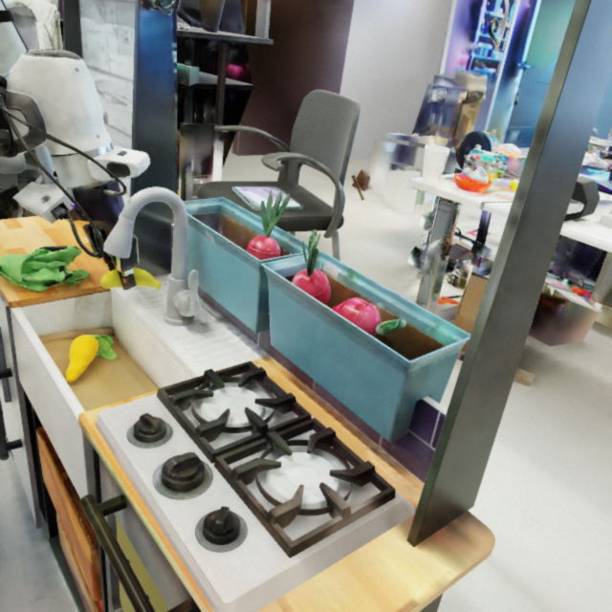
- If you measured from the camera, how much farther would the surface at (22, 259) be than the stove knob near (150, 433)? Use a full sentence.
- The front-to-back separation from the stove knob near (150, 433) back to the surface at (22, 259) is 12.0 inches.
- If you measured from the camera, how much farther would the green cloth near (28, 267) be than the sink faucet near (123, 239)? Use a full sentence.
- The front-to-back separation from the sink faucet near (123, 239) back to the green cloth near (28, 267) is 7.0 inches.
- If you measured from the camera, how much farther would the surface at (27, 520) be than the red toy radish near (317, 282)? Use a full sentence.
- The front-to-back separation from the red toy radish near (317, 282) back to the surface at (27, 520) is 20.2 inches.
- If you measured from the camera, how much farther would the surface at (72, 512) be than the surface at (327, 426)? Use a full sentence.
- The front-to-back separation from the surface at (327, 426) back to the surface at (72, 512) is 5.8 inches.
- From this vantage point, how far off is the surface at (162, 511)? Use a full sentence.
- The camera's distance to the surface at (162, 511) comes out to 21.1 inches.
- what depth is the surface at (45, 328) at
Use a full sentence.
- The camera's distance to the surface at (45, 328) comes out to 37.0 inches.
